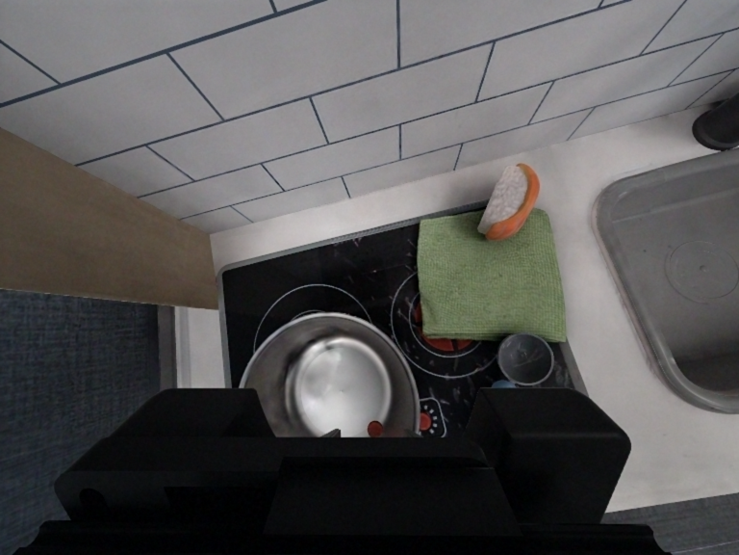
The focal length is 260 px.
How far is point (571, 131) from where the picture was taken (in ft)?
0.72

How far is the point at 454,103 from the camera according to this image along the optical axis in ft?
0.55

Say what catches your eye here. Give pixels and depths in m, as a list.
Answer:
- grey spoon (531, 353): 0.194 m

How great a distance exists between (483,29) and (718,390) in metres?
0.28

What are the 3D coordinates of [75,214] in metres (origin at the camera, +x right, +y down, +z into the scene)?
(-0.165, -0.035, 0.147)

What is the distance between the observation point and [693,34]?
0.505 feet

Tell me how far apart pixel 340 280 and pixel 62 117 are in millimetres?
179

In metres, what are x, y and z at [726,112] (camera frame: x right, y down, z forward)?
(0.271, -0.125, 0.198)

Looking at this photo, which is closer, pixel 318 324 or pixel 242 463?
pixel 242 463

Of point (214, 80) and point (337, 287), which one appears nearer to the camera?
point (214, 80)

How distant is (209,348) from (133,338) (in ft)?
0.40

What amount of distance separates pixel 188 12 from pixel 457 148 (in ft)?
0.59

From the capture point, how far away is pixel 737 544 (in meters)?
0.64

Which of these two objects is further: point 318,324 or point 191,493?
point 318,324

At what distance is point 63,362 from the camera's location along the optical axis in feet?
0.73

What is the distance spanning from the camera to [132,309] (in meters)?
0.29

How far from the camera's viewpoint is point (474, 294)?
20.7 centimetres

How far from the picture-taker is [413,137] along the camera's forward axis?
0.618 ft
